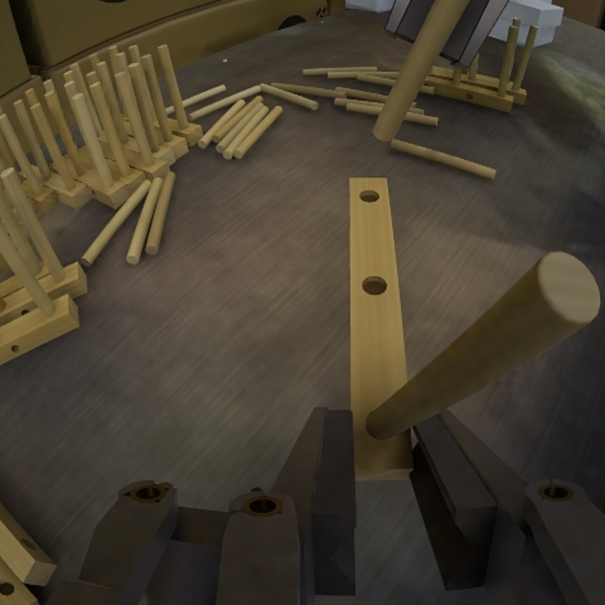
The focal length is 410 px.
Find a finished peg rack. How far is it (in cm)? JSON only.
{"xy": [149, 169], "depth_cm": 30.6}
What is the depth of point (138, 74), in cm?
26.1
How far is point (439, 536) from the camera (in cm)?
7.6
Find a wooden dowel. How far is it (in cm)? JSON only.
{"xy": [548, 284], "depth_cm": 4.1}
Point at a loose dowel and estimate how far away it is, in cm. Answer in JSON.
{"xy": [163, 207], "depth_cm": 28.2}
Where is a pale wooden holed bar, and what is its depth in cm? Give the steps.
Position in the image: (371, 314)
Edge pixels: (350, 330), (401, 327)
Span in the image = √((401 - 350)² + (330 - 327)²) = 51 px
Physical span ≈ 1.8 cm
Depth = focal length · physical span / span in the image = 410 · 1.8 / 51 = 14.5 cm
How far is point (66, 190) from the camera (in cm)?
29.5
